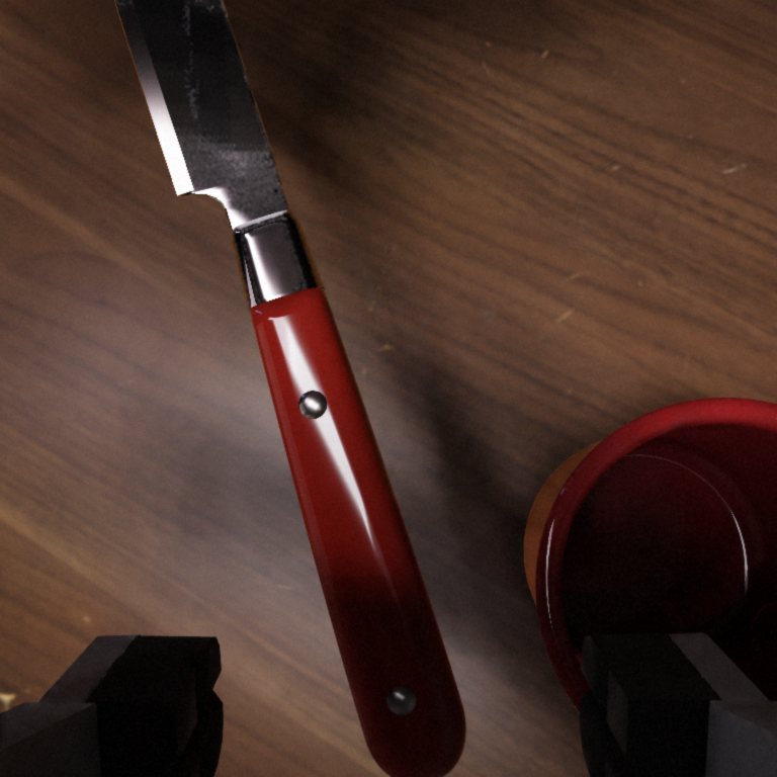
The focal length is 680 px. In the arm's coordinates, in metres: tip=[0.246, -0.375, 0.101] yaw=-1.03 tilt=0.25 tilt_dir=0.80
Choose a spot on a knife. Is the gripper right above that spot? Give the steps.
Knife: pixel (218, 145)
Going straight down, the gripper lands at: (409, 637)
Error right in the picture ≈ -0.033 m
Error up in the picture ≈ 0.084 m
Picture right, in the arm's axes = (cos(yaw), sin(yaw)) = (cos(-1.03), sin(-1.03)) = (0.515, -0.857)
Picture up, in the arm's axes = (-sin(yaw), cos(yaw)) = (0.857, 0.515)
Move = error right × picture right + error up × picture up = -0.033 × (0.515, -0.857) + 0.084 × (0.857, 0.515) = (0.055, 0.072) m
New position = tip + move = (0.246, -0.375) + (0.055, 0.072) = (0.301, -0.303) m
Distance to move = √(0.055² + 0.072²) = 0.091 m
Lined up (within 0.02 m)? 0.091 ≥ 0.02, so no
